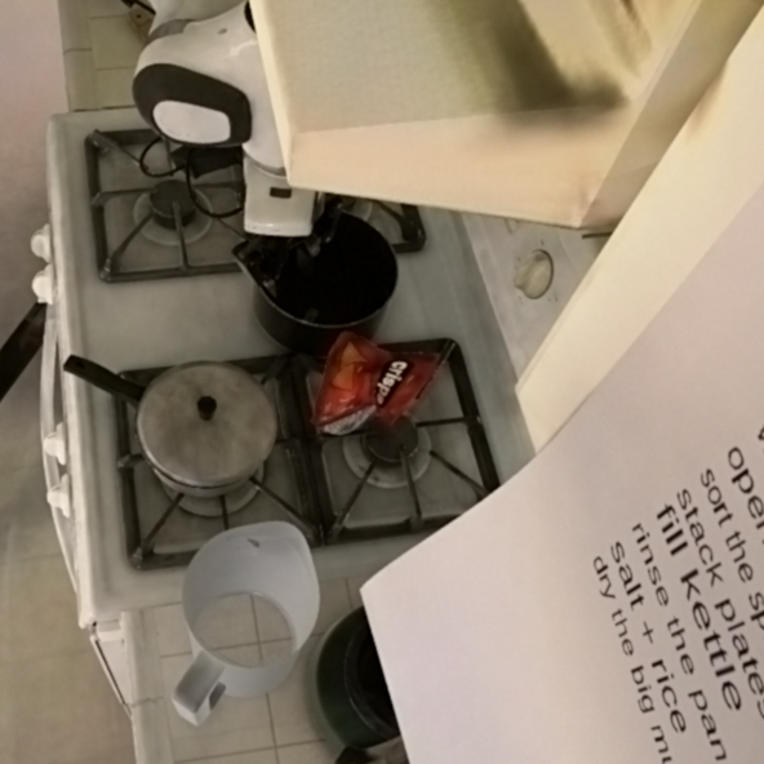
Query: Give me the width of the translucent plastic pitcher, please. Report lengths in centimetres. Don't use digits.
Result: thirteen centimetres
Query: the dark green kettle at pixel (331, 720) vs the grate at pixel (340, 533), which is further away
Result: the grate
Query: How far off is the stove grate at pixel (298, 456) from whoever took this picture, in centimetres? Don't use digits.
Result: one hundred six centimetres
